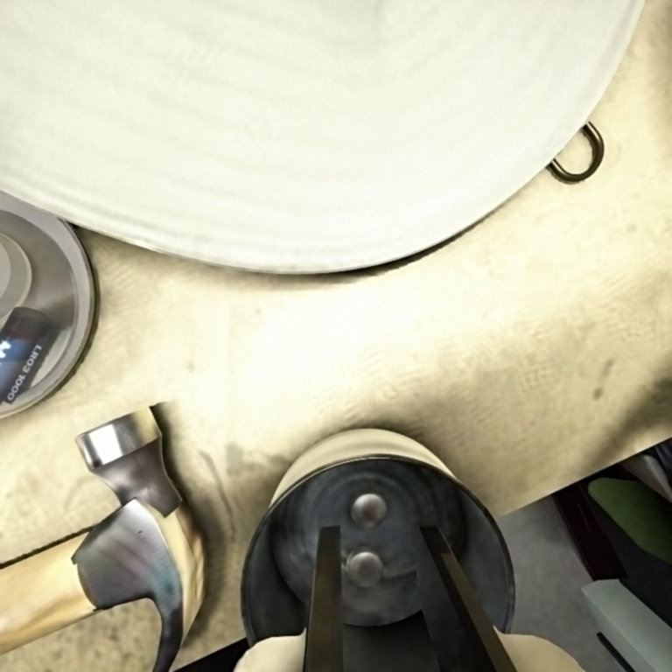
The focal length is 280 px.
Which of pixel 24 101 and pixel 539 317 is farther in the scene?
pixel 539 317

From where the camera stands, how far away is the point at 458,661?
53 mm

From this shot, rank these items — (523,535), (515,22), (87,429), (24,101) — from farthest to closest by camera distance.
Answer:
(523,535), (87,429), (515,22), (24,101)

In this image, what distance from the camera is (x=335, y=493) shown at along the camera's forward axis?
118 mm

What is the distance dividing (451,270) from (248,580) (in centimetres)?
13.7

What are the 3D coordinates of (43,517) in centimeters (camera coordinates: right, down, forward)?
(-12.7, 7.9, 12.0)

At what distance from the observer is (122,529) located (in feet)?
0.33

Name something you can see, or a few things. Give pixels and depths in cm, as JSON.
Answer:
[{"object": "small metal hook", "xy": [581, 177], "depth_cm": 11.8}, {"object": "hammer", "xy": [143, 556], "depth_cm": 10.0}]

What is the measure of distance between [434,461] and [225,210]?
4.27 inches

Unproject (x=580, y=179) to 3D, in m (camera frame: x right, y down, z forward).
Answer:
(0.105, -0.067, 0.118)

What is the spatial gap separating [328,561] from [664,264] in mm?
177

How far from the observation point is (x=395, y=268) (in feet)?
0.40

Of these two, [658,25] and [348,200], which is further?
[658,25]

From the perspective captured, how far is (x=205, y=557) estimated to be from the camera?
0.383 ft

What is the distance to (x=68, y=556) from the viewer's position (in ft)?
0.33

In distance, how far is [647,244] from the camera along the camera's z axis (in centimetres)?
12.1

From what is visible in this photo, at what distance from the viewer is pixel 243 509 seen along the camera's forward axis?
120 mm

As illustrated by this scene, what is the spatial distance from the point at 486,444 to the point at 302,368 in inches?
3.40
